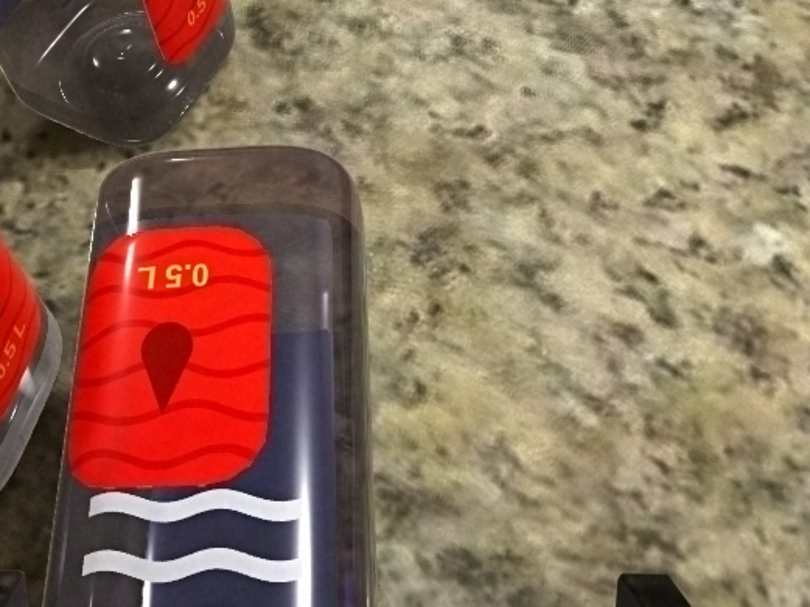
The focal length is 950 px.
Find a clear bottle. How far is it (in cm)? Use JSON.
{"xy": [182, 514], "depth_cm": 16.7}
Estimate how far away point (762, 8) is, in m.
0.288
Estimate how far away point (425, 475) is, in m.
0.228
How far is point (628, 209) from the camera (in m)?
0.258
